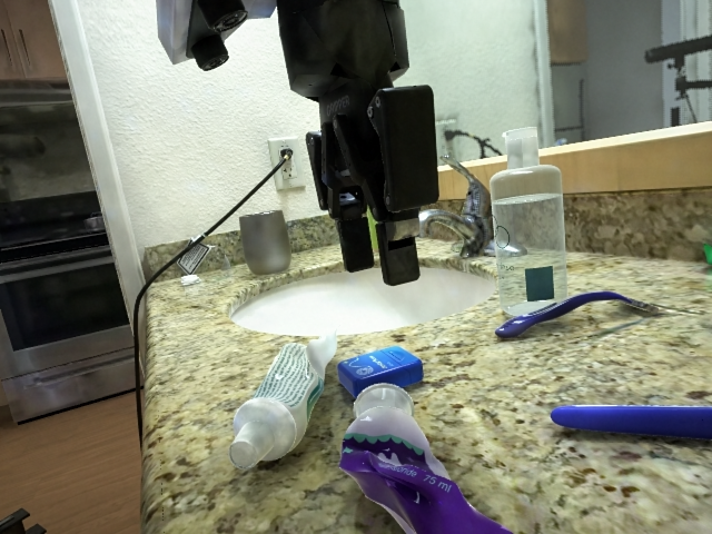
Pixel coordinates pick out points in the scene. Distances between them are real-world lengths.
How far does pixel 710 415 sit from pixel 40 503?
2.108m

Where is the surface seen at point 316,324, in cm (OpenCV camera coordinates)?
(-7.1, 10.3, 80.4)

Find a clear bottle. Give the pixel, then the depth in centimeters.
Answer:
(536, 263), 37.2 centimeters

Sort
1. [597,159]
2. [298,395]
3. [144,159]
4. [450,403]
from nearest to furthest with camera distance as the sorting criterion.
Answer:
[298,395]
[450,403]
[597,159]
[144,159]

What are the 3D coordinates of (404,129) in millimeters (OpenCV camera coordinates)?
(23, -66, 216)

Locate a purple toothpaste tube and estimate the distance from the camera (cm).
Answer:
(432, 505), 15.5 cm

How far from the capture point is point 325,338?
1.099ft

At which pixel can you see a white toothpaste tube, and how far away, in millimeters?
(292, 395), 248 millimeters

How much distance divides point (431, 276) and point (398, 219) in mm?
539

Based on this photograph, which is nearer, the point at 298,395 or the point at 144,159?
the point at 298,395

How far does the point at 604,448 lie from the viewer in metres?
0.210

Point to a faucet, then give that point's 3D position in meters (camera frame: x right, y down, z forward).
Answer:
(477, 208), at (0.185, -0.089, 0.681)

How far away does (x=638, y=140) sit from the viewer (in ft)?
1.670

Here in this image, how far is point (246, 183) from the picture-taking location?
3.267 feet

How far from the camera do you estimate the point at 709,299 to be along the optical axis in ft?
1.219

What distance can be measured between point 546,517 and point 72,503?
1956mm

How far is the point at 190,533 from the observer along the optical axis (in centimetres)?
19.6

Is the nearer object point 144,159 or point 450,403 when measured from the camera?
point 450,403

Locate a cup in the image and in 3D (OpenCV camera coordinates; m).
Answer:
(270, 251), at (-0.149, -0.026, 0.786)

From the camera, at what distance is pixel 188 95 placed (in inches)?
36.57

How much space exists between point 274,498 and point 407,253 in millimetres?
144

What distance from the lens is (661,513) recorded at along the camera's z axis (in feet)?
0.554
